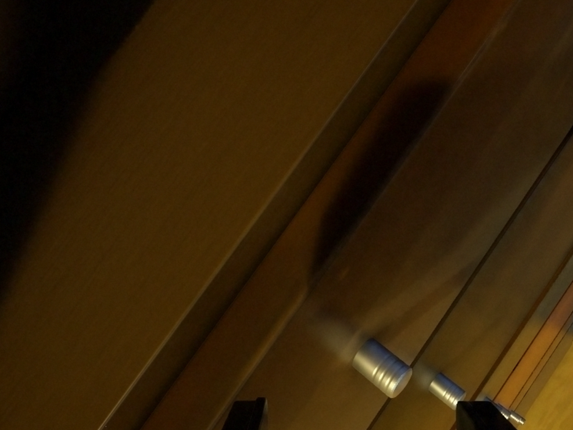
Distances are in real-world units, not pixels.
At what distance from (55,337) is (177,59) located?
83 mm

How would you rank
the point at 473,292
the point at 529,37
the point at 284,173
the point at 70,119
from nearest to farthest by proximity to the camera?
the point at 284,173
the point at 529,37
the point at 70,119
the point at 473,292

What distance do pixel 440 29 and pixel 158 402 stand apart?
118mm

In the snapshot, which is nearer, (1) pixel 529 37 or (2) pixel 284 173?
(2) pixel 284 173

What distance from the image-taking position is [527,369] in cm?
63.8

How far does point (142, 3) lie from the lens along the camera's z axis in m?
0.172

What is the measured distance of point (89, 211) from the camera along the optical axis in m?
0.148

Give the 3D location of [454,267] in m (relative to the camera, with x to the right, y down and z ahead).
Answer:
(0.065, 0.020, 0.204)

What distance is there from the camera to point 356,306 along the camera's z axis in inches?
5.94

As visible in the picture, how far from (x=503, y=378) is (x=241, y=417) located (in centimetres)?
46.6

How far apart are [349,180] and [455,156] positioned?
39 mm

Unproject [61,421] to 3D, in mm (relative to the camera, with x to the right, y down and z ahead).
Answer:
(-52, 48, 128)

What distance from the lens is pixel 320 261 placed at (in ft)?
0.415

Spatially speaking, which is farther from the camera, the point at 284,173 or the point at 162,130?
the point at 162,130

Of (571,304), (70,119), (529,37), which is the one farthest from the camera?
(571,304)

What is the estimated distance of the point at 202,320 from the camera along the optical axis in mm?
130

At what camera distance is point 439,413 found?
34.8cm

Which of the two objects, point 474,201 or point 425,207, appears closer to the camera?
point 425,207

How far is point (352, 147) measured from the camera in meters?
0.133

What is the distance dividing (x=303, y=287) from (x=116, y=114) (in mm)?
78

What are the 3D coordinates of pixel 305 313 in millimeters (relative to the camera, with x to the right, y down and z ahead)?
(5, 24, 129)

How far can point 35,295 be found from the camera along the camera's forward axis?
0.478ft

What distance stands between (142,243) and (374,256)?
61mm
